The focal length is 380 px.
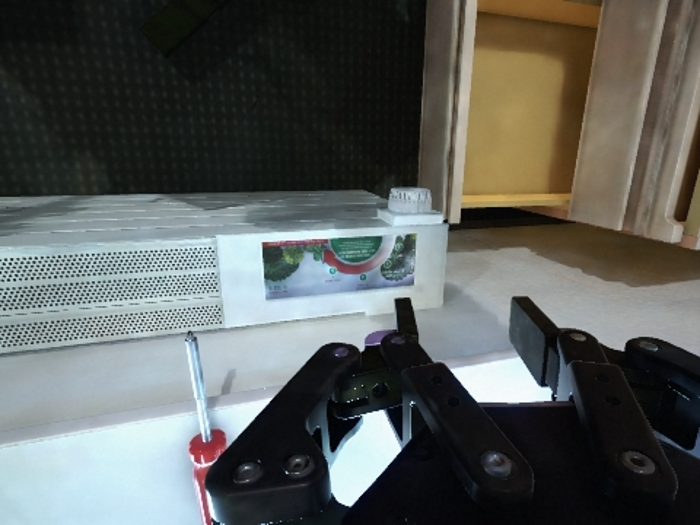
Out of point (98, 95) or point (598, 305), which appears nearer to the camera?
point (598, 305)

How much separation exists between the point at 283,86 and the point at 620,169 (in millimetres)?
781

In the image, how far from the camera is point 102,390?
381mm

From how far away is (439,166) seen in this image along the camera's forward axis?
2.099 ft

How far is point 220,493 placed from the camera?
2.84 inches

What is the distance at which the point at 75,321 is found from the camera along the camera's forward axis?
17.49 inches

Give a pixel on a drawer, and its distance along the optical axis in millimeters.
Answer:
(636, 44), 519 millimeters

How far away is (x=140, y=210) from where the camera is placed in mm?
628

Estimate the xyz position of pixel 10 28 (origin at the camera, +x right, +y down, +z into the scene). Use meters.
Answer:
(-0.694, -0.483, 0.833)

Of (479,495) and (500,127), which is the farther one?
(500,127)

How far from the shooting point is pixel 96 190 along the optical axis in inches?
37.39

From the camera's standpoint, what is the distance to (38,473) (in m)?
0.303

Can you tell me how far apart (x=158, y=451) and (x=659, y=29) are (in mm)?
768

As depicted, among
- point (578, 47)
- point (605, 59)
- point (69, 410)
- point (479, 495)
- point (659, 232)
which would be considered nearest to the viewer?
point (479, 495)

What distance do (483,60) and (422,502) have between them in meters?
0.762

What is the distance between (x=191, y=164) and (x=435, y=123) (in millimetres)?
637

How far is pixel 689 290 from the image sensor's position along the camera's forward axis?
1.969 feet

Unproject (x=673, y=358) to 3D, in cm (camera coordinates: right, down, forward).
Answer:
(9.2, 2.7, 10.1)
